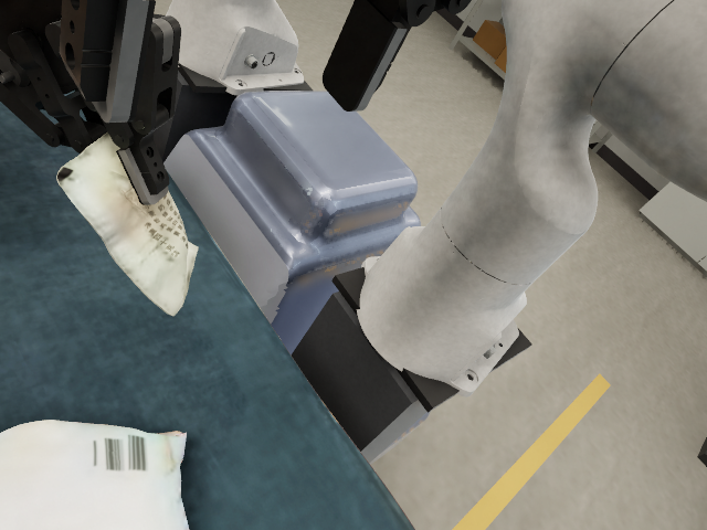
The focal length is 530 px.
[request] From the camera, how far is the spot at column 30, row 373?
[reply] 370 mm
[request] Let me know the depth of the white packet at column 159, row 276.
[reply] 338 mm
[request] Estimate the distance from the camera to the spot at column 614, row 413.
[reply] 1886 mm
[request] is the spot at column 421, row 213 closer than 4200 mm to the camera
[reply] yes
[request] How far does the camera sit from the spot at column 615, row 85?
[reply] 346 mm
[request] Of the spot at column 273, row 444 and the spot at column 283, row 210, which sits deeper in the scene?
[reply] the spot at column 283, row 210
